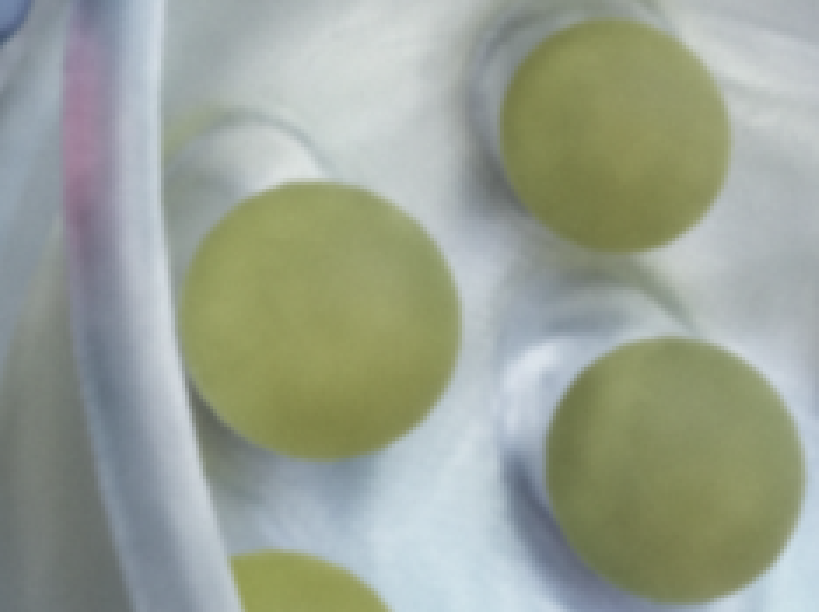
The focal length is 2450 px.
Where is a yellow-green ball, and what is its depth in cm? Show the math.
Position in the image: (316, 337)
Endpoints: (178, 319), (462, 319)
Apparent size = 462 - 178 = 284 px
Actual size: about 3.3 cm
Depth = focal length * actual size / apparent size = 2450 * 3.3 / 284 = 28.5 cm
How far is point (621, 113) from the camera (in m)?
0.331
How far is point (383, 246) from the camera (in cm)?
28.6
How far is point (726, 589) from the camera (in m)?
0.317
